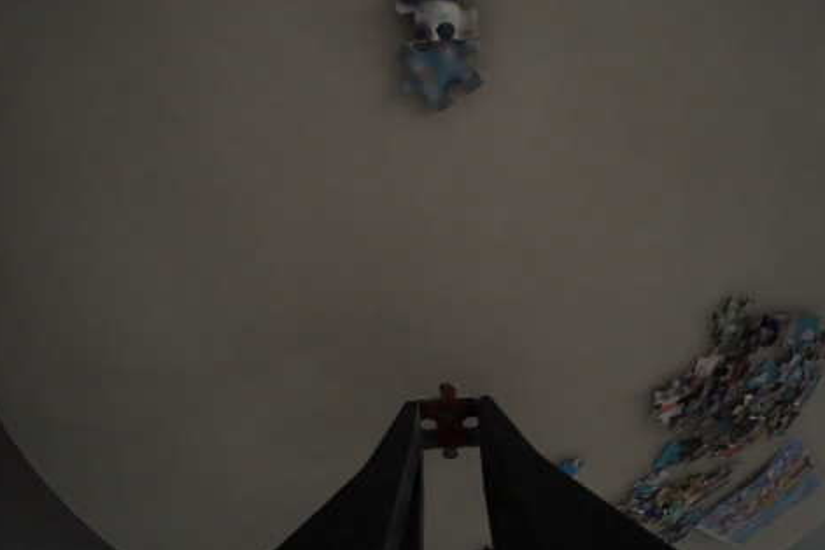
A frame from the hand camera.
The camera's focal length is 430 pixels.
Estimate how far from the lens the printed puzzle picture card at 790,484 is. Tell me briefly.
Depth: 220 mm.
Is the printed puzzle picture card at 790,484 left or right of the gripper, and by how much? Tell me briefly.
Probably 265 mm right.
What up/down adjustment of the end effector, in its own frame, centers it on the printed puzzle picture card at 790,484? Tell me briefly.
Shift 158 mm down to line up.
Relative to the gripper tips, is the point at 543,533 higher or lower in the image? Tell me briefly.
The point at 543,533 is lower in the image.
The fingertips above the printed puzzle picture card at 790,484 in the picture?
Yes.
